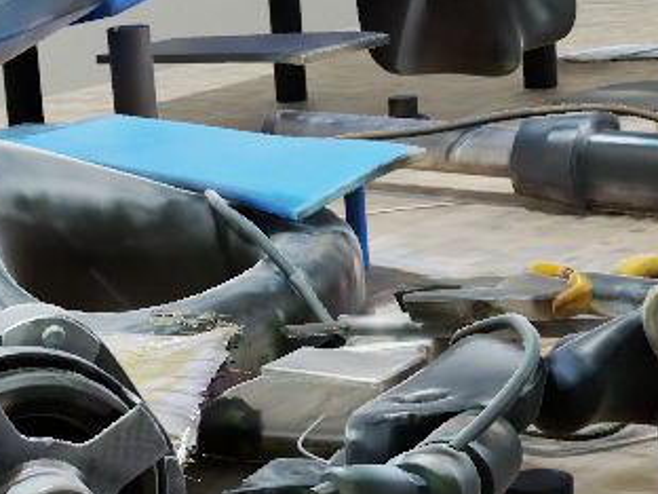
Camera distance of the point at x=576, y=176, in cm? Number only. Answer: 108.6
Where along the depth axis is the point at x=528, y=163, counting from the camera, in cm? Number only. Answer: 110.1
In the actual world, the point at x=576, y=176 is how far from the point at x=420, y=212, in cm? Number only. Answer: 8.2
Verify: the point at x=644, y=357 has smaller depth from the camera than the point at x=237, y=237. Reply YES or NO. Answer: YES
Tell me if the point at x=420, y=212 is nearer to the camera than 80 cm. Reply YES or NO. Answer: NO
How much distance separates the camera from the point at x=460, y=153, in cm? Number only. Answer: 113.0
